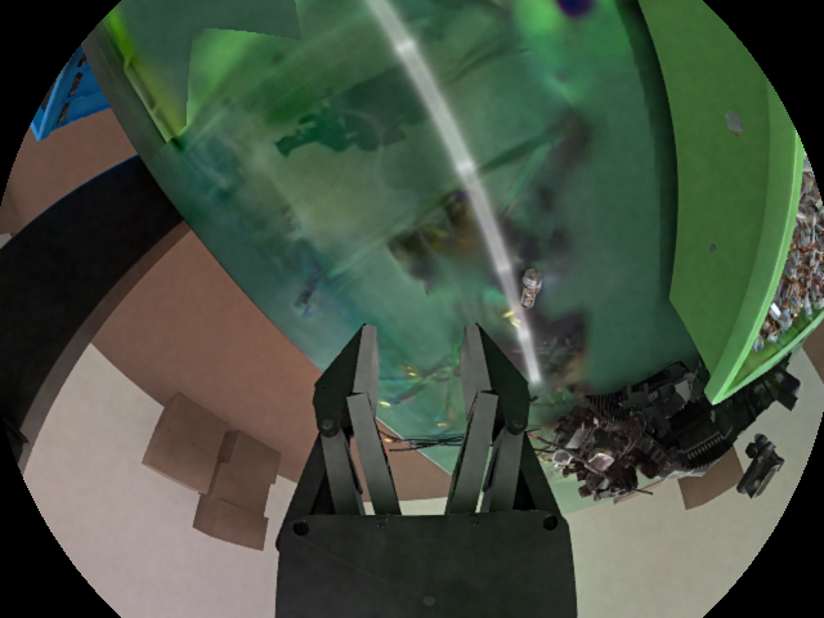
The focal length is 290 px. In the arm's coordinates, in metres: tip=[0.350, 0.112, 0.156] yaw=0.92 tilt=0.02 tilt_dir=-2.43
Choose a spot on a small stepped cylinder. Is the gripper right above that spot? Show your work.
Small stepped cylinder: at (533, 285)
Going straight down, the gripper lands at: (419, 267)
Gap right in the picture ≈ 0.077 m
Gap up in the picture ≈ -0.003 m
Picture right, in the arm's axes = (cos(yaw), sin(yaw)) = (cos(0.92), sin(0.92)) = (0.606, 0.796)
Picture up, in the arm's axes = (-sin(yaw), cos(yaw)) = (-0.796, 0.606)
Move = gap right · picture right + gap up · picture up = 0.077 · (0.606, 0.796) + (-0.003) · (-0.796, 0.606) = (0.049, 0.059) m
Target = tip + move = (0.350, 0.112) + (0.049, 0.059) = (0.399, 0.171) m
Length of the move = √(0.049² + 0.059²) = 0.077 m
Lined up (within 0.02 m)? 0.077 ≥ 0.02, so no
